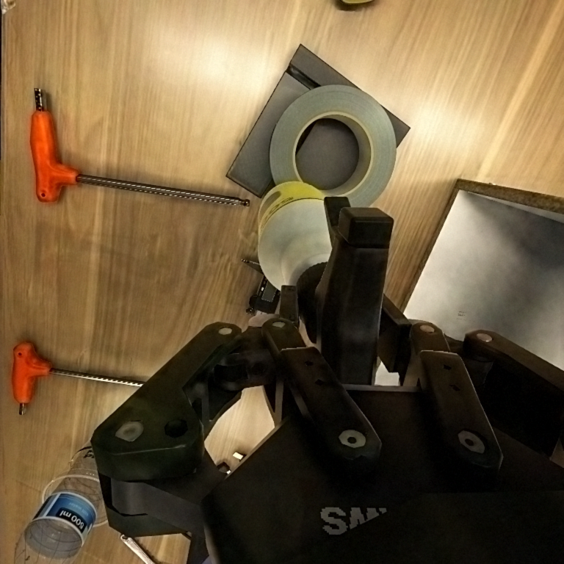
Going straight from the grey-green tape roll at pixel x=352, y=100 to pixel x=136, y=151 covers 247 millimeters.
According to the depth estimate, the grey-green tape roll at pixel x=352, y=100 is 339 millimeters from the camera.
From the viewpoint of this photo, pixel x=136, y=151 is 415 millimeters away.
